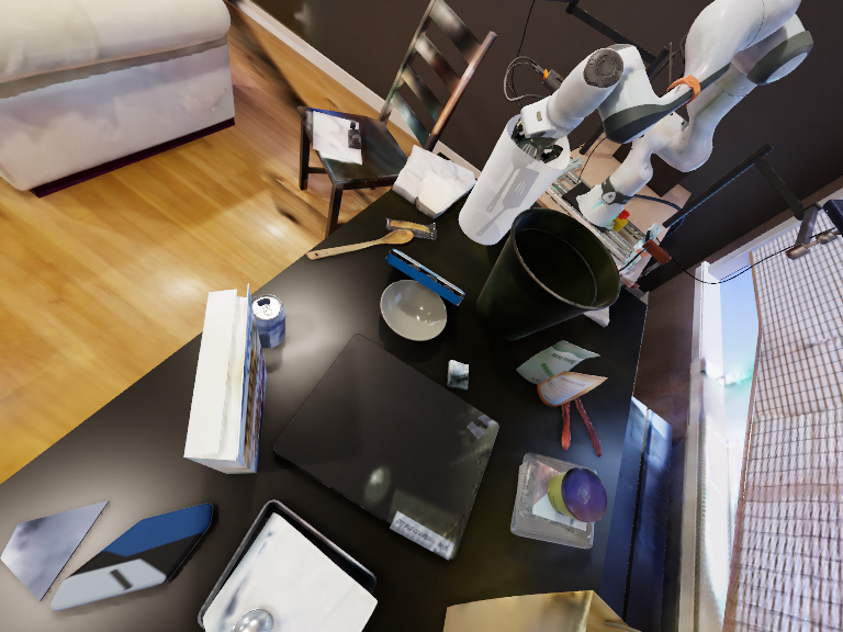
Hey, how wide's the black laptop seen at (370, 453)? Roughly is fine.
about 38 cm

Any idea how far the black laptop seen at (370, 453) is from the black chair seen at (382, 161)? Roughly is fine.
about 138 cm

